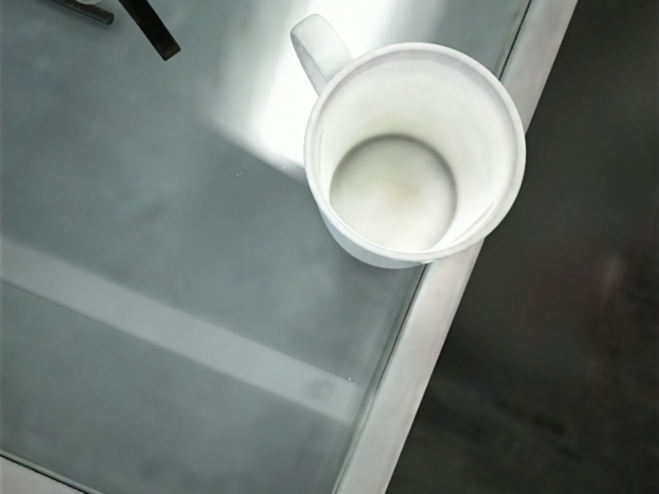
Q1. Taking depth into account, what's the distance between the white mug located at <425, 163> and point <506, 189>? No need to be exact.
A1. 11 cm.

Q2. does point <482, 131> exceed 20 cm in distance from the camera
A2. Yes.

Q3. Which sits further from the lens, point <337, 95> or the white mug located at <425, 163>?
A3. The white mug located at <425, 163>.

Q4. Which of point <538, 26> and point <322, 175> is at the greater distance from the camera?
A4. Point <538, 26>.

